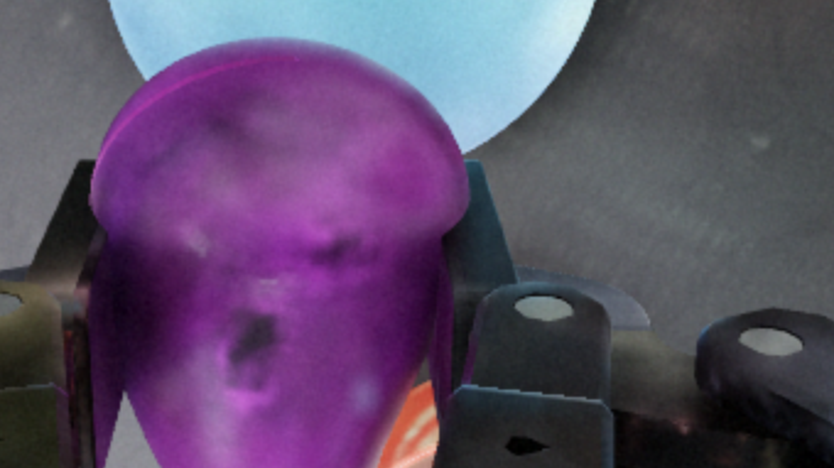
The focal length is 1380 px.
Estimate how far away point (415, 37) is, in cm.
27.4
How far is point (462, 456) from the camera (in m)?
0.091
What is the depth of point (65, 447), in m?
0.093
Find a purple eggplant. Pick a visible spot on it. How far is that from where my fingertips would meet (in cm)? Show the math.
Where the fingertips would meet: at (281, 235), depth ≈ 16.9 cm
Purple eggplant: at (298, 194), depth ≈ 13.4 cm
Ahead = object depth − fingertip depth = 13.4 − 16.9 = -3.5 cm
Right of the fingertips ≈ 0.2 cm
Down from the fingertips ≈ -0.8 cm
Distance = √(ahead² + right² + down²) = √((-3.5)² + 0.2² + (-0.8)²) = 3.6 cm
